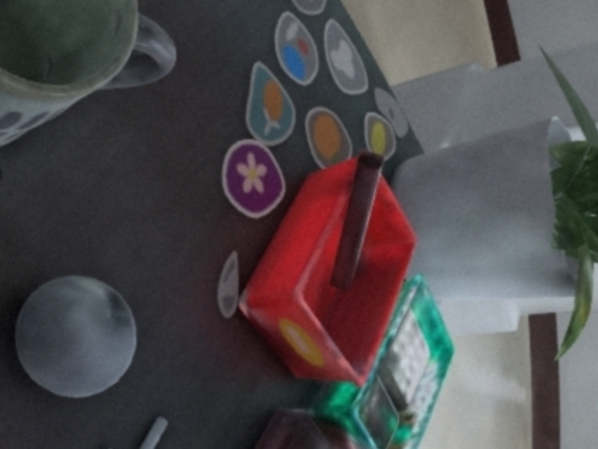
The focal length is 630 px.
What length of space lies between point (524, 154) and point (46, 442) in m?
0.41

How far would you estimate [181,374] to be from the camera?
36.0 centimetres

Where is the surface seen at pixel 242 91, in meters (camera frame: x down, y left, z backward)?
(-0.096, 0.039, -0.449)

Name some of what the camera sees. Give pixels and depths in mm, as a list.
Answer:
- purple flower sticker (246, 169): 435 mm
- grey green cup (77, 30): 280 mm
- grey ball (91, 334): 253 mm

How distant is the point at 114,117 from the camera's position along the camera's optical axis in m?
0.35

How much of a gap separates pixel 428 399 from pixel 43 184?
34.2cm

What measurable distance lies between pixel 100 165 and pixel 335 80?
27.4 centimetres

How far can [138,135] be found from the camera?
365mm

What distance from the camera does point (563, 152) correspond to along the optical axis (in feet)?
1.83

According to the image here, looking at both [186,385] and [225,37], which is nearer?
[186,385]

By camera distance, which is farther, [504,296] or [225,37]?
[504,296]

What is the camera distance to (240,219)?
1.391 feet

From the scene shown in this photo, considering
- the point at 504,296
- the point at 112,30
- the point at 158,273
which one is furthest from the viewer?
the point at 504,296

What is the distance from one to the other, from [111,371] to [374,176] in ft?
0.73

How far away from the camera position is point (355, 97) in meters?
0.58

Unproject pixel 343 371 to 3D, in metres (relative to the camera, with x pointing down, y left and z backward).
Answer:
(0.095, -0.030, -0.407)

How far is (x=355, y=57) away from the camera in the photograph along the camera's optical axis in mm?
590

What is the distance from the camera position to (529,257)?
0.50m
